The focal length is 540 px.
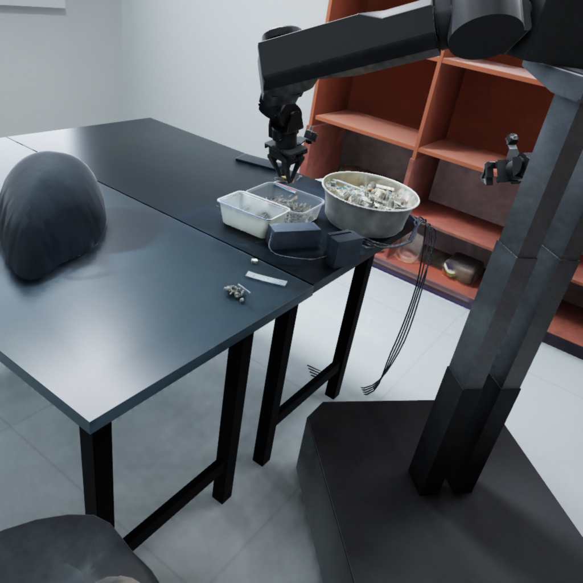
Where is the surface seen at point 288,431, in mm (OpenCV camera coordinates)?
(-11, 471, 1814)

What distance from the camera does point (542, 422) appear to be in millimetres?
2050

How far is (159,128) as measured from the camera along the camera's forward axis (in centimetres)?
206.9

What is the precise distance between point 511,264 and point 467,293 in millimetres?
1715

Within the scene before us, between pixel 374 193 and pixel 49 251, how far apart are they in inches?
34.32

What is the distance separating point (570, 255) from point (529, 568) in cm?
71.8

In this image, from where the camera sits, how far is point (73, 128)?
1.908 metres

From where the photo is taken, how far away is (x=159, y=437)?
171.0 cm

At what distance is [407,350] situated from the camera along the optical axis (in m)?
2.326

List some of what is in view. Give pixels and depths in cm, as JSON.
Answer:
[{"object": "dark blue-grey box", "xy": [298, 239], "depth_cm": 133.8}, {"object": "white plastic tub", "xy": [230, 207], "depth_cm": 136.6}, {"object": "black power adaptor", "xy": [345, 250], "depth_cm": 127.8}, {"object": "large round bowl", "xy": [391, 224], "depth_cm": 144.9}, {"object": "dark grey bag", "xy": [61, 193], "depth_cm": 109.7}]

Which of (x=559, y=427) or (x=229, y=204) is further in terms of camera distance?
(x=559, y=427)

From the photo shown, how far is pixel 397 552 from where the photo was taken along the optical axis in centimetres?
120.3

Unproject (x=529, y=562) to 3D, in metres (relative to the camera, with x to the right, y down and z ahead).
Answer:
(0.542, 0.617, 1.232)

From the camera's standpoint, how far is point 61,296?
40.36 inches

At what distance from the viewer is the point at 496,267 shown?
1.068m

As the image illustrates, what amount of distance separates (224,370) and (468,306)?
4.414 feet

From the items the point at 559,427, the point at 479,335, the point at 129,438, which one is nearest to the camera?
the point at 479,335

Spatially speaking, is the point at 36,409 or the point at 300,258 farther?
the point at 36,409
